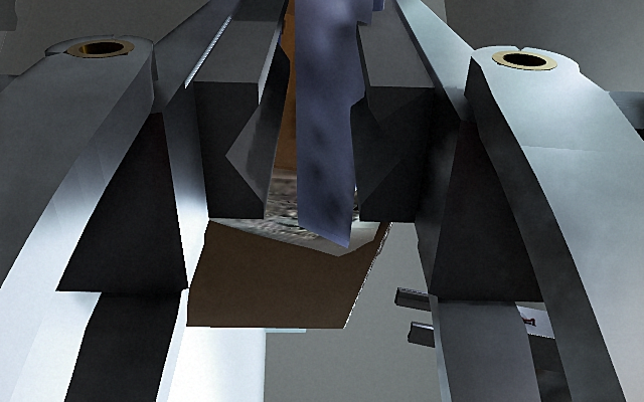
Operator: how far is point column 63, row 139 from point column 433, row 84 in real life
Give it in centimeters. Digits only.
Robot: 4
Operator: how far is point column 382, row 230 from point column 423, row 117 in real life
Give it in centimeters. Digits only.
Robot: 44
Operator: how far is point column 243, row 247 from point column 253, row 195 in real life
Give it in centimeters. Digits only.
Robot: 50
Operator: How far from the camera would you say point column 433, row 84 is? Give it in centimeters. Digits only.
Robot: 6
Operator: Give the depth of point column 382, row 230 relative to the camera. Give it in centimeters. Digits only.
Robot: 49
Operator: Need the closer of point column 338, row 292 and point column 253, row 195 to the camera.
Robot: point column 253, row 195
